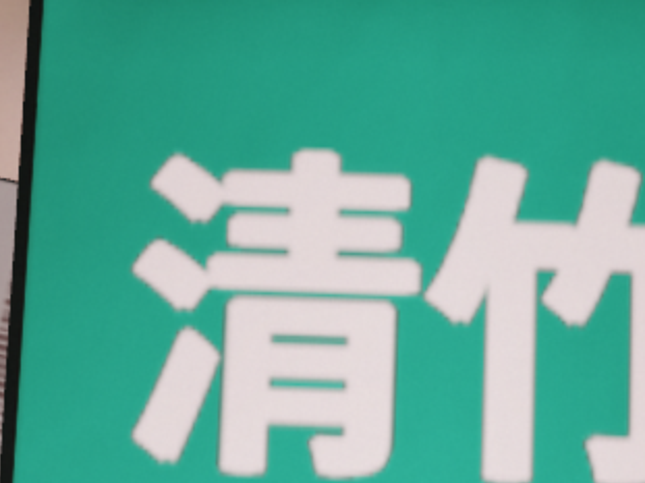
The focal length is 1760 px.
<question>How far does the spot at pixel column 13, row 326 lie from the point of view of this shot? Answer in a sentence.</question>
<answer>In this image, the depth of the spot at pixel column 13, row 326 is roughly 11.4 cm.</answer>
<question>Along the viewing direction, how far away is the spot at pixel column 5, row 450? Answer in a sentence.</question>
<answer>The range from the camera to the spot at pixel column 5, row 450 is 11.3 cm.</answer>
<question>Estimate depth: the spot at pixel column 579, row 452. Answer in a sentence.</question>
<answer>The camera sees the spot at pixel column 579, row 452 at a depth of 11.1 cm.</answer>
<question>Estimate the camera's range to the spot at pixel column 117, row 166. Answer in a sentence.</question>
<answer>The z-distance from the camera to the spot at pixel column 117, row 166 is 11.4 cm.</answer>
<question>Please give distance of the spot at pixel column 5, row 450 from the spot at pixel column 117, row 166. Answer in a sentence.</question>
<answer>A string stretched from the spot at pixel column 5, row 450 to the spot at pixel column 117, row 166 would measure 1.9 cm.</answer>
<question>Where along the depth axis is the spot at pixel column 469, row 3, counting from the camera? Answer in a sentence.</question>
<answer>From the look of it, the spot at pixel column 469, row 3 is 11.4 cm from the camera.</answer>
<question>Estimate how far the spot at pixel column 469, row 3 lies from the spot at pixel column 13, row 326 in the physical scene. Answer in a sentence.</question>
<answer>The Euclidean distance from the spot at pixel column 13, row 326 to the spot at pixel column 469, row 3 measures 3.6 cm.</answer>
